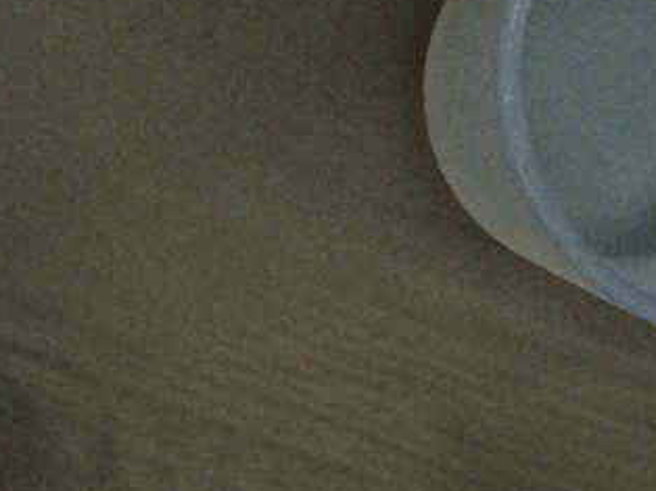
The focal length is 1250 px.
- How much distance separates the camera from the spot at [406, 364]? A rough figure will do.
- 27 cm.
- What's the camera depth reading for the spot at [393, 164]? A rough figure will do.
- 27 cm.
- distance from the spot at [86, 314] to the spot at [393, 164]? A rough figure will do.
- 7 cm.
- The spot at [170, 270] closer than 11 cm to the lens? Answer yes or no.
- No.
